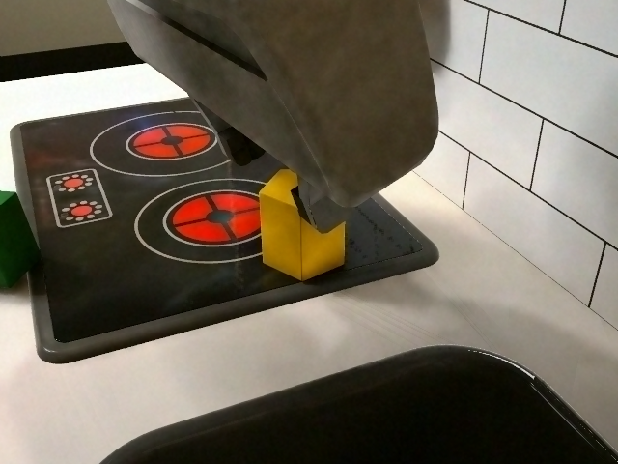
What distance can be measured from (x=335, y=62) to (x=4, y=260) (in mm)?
208

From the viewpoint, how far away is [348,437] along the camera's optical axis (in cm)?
26.3

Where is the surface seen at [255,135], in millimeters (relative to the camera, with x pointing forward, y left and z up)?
(236, 19, 33)

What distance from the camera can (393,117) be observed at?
0.19m

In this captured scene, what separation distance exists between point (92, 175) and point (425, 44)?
11.06 inches

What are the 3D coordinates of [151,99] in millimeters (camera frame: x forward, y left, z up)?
(539, 125, 105)

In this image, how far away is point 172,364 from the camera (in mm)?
276

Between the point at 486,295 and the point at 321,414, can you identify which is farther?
the point at 486,295

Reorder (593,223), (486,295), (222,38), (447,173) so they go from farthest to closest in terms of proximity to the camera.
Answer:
1. (447,173)
2. (486,295)
3. (593,223)
4. (222,38)

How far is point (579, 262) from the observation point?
304 millimetres

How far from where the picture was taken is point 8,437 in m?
0.24

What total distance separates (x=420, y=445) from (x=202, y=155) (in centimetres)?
24.0

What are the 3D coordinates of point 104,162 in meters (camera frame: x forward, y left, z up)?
(0.430, 0.129, 0.044)

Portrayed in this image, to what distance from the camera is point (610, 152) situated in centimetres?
27.3

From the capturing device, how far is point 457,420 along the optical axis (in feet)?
0.92

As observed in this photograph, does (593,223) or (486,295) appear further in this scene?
(486,295)

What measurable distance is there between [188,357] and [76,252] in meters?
0.10

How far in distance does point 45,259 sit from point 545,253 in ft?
0.80

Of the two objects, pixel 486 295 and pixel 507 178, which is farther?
pixel 507 178

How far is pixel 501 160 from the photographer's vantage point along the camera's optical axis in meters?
0.34

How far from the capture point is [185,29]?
0.25 metres

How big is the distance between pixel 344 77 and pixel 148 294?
0.17 m

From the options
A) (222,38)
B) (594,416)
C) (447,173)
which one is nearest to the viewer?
(222,38)
